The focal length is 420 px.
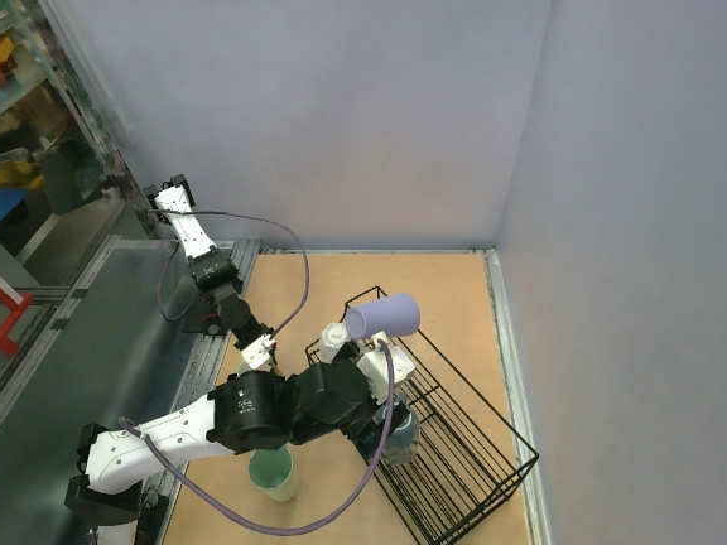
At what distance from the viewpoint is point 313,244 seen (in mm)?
1389

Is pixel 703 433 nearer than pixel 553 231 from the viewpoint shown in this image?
Yes

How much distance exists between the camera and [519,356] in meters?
1.064

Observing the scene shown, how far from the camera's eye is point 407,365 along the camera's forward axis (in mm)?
549

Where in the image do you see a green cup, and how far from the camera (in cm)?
(279, 474), 88.8 cm

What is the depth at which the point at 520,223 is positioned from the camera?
3.516 ft

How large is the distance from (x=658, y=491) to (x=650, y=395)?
0.103 metres

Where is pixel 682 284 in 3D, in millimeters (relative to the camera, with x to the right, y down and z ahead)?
(326, 13, 460)

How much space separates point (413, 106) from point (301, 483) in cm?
90.9

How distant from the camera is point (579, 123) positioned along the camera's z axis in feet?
2.395

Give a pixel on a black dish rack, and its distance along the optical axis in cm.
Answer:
[458,536], 76.2 cm

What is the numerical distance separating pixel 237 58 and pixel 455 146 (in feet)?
1.915

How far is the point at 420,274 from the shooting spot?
4.118 feet

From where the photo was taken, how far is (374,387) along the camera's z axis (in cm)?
50.4

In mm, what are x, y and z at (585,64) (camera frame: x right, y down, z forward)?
(358, -338, 717)

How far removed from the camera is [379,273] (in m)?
1.268

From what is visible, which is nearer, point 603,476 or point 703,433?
point 703,433

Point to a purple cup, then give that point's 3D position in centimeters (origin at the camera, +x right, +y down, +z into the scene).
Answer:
(384, 314), at (3.6, 7.8, 77.5)

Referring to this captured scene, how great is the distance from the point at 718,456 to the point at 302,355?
839 mm

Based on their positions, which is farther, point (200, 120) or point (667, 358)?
point (200, 120)
